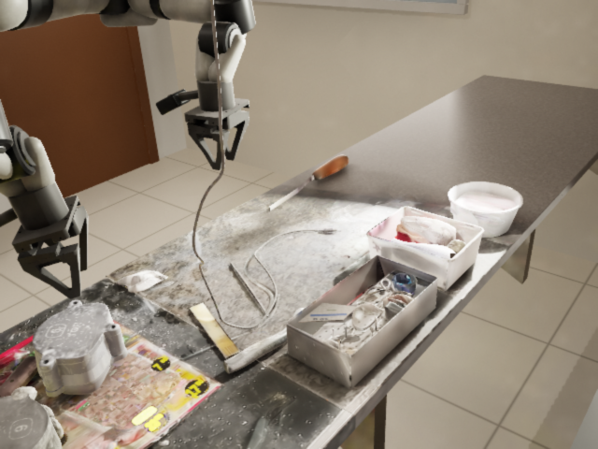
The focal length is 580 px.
What's the range from the camera to the grey chunky cylinder at pixel x=65, y=340?
[A] 8.0in
[B] 50.7in
[C] 14.9in
[D] 27.4in

D

depth from camera for the yellow strip at pixel x=223, y=346
[A] 30.2in
[B] 42.8in
[C] 21.3in
[D] 60.8in

A

Which is closer: pixel x=15, y=360, pixel x=123, y=432?
[A] pixel x=123, y=432
[B] pixel x=15, y=360

A

Work out how far the rectangular tray at pixel x=350, y=372 is from the camera's viewpoint.
[A] 26.8in
[B] 178.1in
[C] 50.4in
[D] 94.7in

A

Let me check the distance from the rectangular tray at pixel x=350, y=372 to the grey chunky cylinder at pixel x=65, y=340.
[A] 13.5in
[B] 25.9in
[C] 94.9in
[D] 49.6in

A

